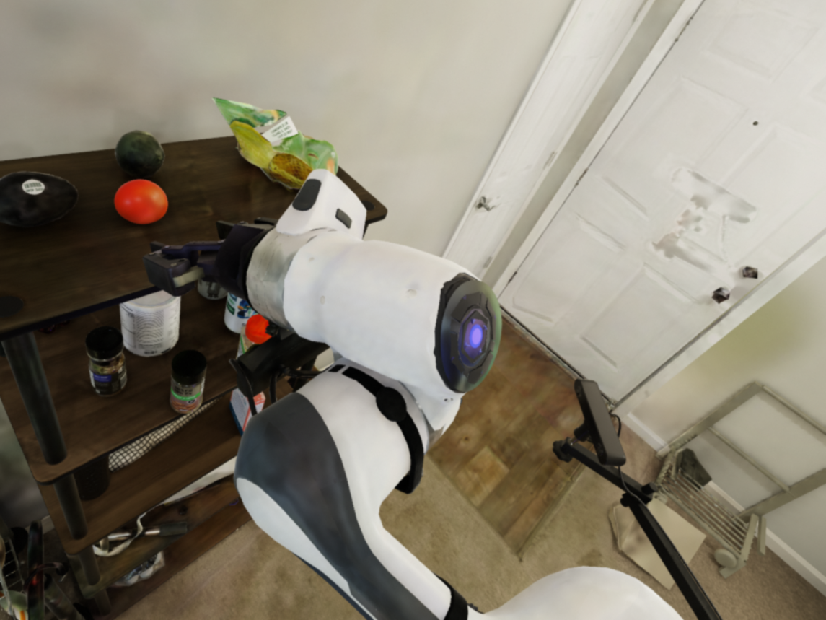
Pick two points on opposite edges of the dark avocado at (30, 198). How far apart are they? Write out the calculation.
Physical size ≈ 6.6 cm
Edges: (26, 227), (35, 171)
Size in pixels = √((35 − 26)² + (227 − 171)²) = 57 px
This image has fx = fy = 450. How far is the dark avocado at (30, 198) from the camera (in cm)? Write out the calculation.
Depth = focal length × physical size / size in pixels = 450 × 6.6 / 57 = 52.1 cm
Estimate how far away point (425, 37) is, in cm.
117.8
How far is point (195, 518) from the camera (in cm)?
130.2
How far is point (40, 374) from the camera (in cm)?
54.1
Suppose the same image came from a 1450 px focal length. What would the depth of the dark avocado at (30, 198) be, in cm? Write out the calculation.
Depth = focal length × physical size / size in pixels = 1450 × 6.6 / 57 = 167.9 cm
